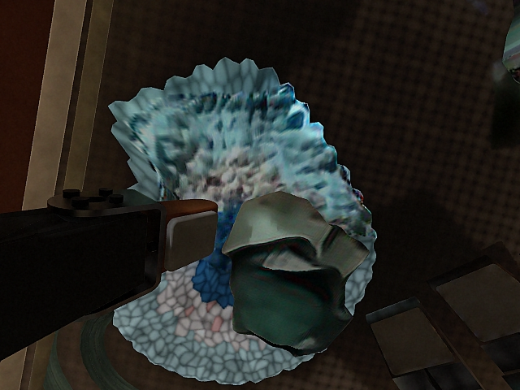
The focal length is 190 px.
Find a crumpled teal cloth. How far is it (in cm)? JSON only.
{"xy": [266, 237], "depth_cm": 11.5}
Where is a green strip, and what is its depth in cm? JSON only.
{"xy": [56, 380], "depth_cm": 13.7}
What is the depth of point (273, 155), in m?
0.125
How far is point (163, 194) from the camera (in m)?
0.125
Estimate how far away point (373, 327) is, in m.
0.101
